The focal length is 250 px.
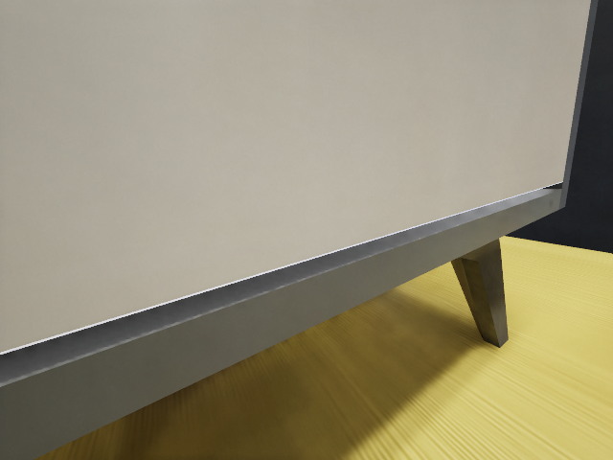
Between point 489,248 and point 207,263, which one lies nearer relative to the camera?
point 207,263

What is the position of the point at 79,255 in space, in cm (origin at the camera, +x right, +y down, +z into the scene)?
(-3.6, 0.4, 4.0)

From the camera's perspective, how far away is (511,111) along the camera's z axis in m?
0.115

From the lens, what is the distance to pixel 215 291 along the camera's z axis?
0.205ft

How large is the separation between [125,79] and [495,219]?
0.148m

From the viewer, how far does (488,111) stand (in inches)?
4.05

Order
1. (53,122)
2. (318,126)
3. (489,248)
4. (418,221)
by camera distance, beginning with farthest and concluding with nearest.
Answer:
(489,248), (418,221), (318,126), (53,122)

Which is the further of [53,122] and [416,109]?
[416,109]

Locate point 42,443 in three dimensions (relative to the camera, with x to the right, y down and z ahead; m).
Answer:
(-0.043, 0.035, 0.041)

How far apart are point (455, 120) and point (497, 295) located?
175 millimetres

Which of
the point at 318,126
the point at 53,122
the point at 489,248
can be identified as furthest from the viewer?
the point at 489,248

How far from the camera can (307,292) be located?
0.066m

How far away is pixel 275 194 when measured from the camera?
0.057 metres

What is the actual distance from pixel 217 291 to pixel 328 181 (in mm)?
39

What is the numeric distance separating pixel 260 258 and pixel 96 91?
40 mm

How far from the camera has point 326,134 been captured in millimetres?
62

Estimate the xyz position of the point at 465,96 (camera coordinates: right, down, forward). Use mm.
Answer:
(58, -49, 92)

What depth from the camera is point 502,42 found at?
0.101 metres

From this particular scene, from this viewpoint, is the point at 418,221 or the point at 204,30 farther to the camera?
the point at 418,221

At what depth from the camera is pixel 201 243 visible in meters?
0.050

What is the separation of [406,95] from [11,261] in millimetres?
94

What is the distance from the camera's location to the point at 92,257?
0.041 metres

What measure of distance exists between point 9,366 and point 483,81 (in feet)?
0.501
